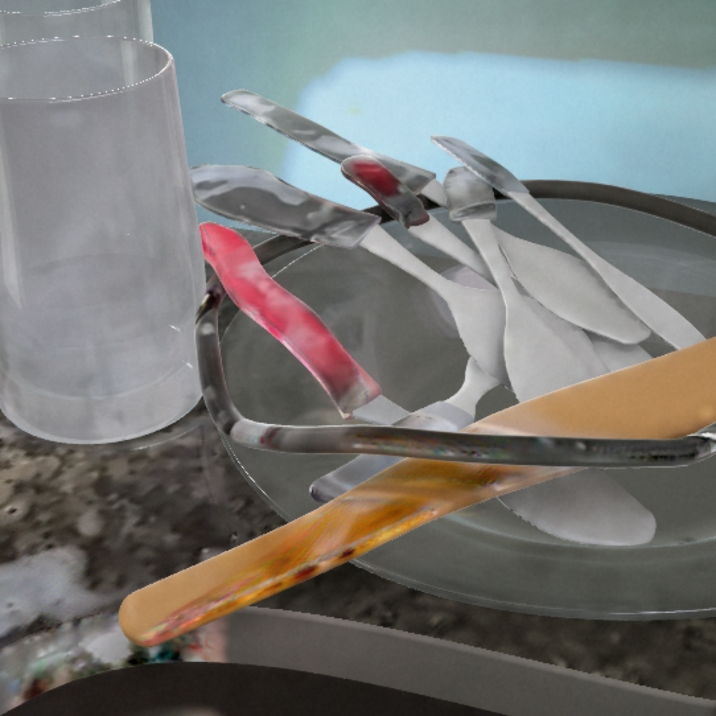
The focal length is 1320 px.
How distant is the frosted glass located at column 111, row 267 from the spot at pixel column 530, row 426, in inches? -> Around 5 inches.
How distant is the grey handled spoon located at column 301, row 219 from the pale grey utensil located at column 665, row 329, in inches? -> Around 5 inches.
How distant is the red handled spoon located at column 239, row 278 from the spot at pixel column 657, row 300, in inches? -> Around 6 inches.
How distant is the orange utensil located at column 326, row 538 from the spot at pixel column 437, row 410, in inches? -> Around 3 inches.
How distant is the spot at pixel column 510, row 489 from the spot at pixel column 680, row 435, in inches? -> Around 2 inches.
